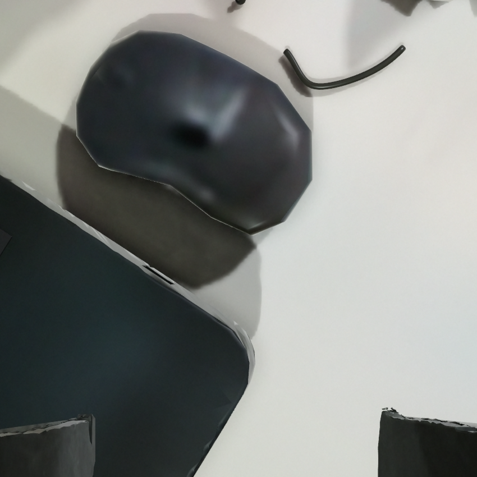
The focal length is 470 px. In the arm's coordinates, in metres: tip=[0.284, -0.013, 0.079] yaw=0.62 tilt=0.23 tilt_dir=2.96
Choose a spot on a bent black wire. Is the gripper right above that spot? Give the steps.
Bent black wire: at (309, 85)
Going straight down, the gripper lands at: (272, 344)
Gap right in the picture ≈ 0.017 m
Gap up in the picture ≈ 0.112 m
Picture right, in the arm's axes = (cos(yaw), sin(yaw)) = (cos(0.62), sin(0.62)) = (0.814, 0.581)
Picture up, in the arm's axes = (-sin(yaw), cos(yaw)) = (-0.581, 0.814)
Move = gap right × picture right + gap up × picture up = 0.017 × (0.814, 0.581) + 0.112 × (-0.581, 0.814) = (-0.051, 0.101) m
New position = tip + move = (0.284, -0.013) + (-0.051, 0.101) = (0.233, 0.088) m
Distance to move = √((-0.051)² + 0.101²) = 0.113 m
Lined up (within 0.02 m)? 0.113 ≥ 0.02, so no
